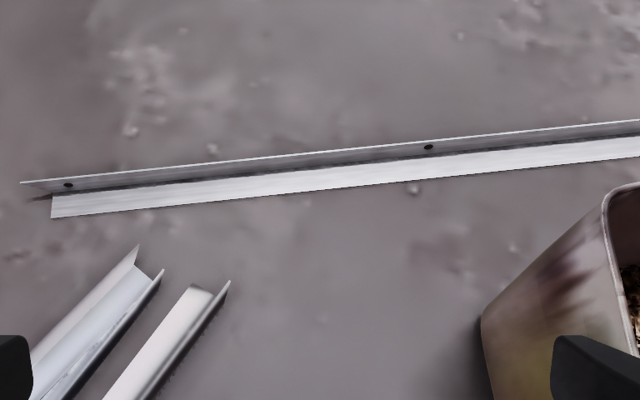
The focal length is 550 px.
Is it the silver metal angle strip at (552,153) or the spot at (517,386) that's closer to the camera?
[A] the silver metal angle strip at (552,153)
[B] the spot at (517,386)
B
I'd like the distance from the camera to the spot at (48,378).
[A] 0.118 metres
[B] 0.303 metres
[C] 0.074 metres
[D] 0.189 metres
B
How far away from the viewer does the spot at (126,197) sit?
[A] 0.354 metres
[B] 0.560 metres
A
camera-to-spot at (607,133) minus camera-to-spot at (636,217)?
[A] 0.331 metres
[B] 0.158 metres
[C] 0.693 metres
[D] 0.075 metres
B
